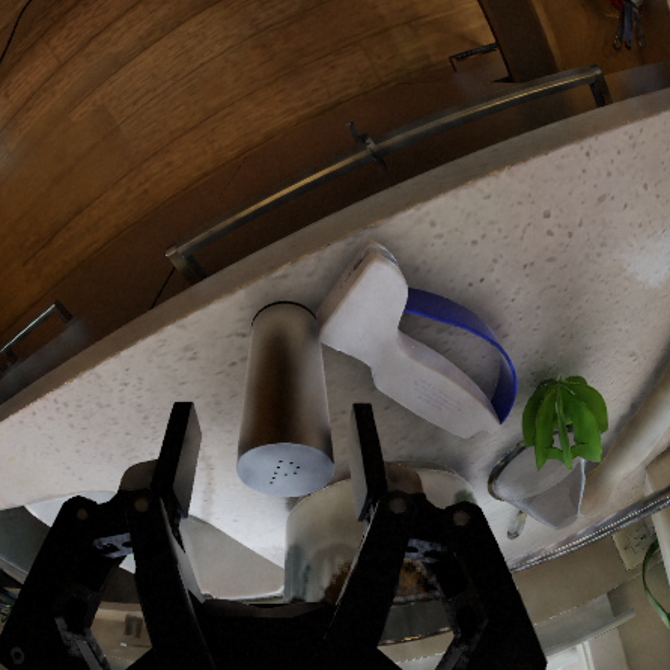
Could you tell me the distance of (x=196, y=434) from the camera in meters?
0.129

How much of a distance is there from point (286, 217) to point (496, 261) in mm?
162

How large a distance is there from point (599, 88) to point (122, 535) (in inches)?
13.77

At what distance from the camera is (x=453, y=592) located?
9.6 cm

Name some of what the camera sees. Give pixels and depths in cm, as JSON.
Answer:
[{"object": "silver cylinder", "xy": [268, 464], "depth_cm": 11.2}]

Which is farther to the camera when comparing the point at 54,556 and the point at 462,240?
the point at 462,240

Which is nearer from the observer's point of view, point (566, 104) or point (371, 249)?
point (371, 249)

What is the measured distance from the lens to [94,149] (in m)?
0.842

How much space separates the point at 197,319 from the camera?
17.2 cm

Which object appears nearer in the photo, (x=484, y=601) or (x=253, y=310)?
(x=484, y=601)

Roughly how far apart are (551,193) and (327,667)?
19.4 centimetres

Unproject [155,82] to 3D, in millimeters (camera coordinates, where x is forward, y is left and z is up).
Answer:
(771, 453, 681)

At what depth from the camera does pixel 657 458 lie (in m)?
0.339

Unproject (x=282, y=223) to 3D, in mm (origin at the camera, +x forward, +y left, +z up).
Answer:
(267, 37, 81)

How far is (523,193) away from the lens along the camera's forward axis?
151 mm

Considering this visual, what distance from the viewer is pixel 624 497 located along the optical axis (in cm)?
40.2

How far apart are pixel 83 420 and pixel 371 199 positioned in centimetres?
22.3

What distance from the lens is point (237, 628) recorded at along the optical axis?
0.227 feet
